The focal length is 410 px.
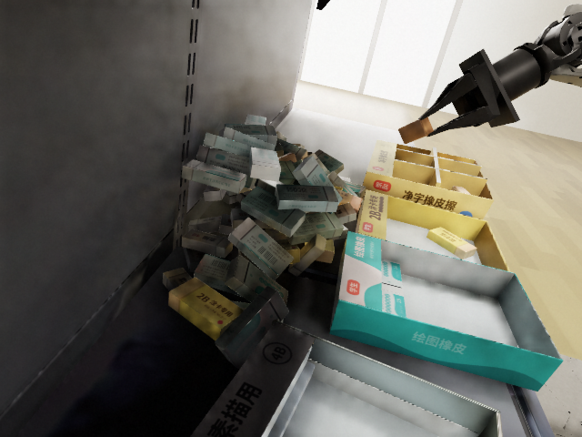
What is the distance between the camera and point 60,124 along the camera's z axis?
189mm

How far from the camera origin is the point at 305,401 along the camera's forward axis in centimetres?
25.7

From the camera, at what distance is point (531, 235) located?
1.890m

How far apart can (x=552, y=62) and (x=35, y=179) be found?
0.579m

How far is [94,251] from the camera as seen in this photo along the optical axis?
9.68 inches

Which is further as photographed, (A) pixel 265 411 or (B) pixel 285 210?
(B) pixel 285 210

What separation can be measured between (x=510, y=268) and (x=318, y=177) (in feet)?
4.752

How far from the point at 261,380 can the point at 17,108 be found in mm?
176

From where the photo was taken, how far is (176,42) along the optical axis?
0.289m

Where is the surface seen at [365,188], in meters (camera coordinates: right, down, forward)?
(0.096, -0.040, 0.529)

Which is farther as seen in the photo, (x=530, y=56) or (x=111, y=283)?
(x=530, y=56)

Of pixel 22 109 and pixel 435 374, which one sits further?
pixel 435 374

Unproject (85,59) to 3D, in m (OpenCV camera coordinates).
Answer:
(-0.099, -0.076, 0.195)

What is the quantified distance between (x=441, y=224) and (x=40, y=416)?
1.484 feet

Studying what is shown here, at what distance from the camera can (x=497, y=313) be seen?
15.12 inches

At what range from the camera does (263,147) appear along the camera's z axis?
1.341 ft

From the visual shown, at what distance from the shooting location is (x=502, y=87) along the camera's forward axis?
51.8 cm
